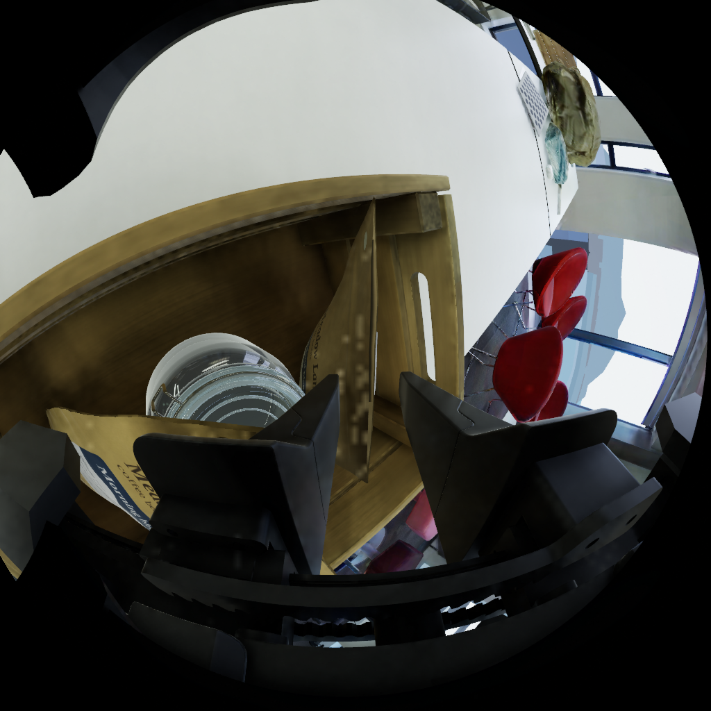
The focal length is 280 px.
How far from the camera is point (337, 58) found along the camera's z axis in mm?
186

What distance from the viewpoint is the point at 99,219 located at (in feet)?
0.399

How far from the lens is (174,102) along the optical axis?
0.122m

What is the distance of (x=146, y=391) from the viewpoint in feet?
0.555

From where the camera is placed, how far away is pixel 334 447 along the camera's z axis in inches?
3.54

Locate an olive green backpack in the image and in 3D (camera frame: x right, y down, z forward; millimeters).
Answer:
[580,151], at (1029, -934, 746)

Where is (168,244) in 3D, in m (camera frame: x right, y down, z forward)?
(-0.055, -0.032, 0.065)

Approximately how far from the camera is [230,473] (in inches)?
1.52

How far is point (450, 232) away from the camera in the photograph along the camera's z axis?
149 mm

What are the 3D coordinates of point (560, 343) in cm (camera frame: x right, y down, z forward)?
(126.0, -7.5, 140.8)

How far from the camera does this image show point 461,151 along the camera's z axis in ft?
1.175

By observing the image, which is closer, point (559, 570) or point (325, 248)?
point (559, 570)

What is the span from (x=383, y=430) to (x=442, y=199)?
8.08 inches

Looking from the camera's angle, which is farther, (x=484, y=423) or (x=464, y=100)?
(x=464, y=100)

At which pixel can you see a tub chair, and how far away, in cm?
(525,384), 154.0 cm

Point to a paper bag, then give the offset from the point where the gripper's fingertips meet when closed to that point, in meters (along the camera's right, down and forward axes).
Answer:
(353, 302), offset (-0.006, -0.037, 0.018)

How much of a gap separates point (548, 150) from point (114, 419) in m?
1.357

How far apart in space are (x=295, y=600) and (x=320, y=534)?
0.045m

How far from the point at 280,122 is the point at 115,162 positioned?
0.144m

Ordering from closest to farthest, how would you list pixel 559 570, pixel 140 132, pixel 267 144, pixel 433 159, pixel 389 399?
pixel 559 570 < pixel 140 132 < pixel 267 144 < pixel 389 399 < pixel 433 159
